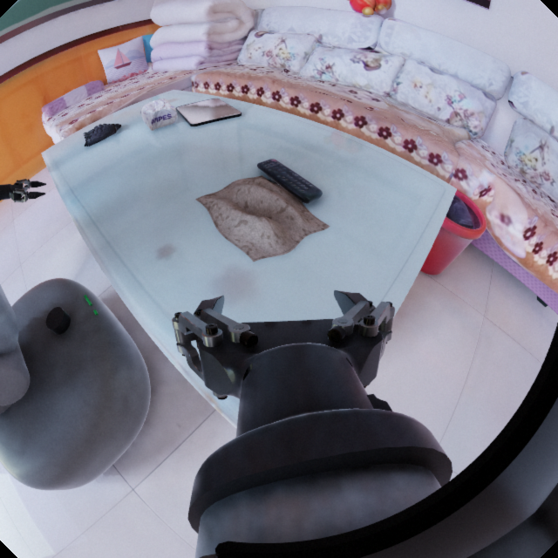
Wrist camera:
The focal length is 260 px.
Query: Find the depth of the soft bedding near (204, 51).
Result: 127.6 centimetres
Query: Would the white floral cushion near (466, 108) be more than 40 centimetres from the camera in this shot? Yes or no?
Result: Yes
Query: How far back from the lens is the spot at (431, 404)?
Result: 64.8 centimetres
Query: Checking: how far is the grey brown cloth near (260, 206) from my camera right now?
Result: 42.2 centimetres
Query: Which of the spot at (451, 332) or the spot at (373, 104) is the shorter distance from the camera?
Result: The spot at (451, 332)
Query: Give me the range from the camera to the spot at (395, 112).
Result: 96.2 centimetres
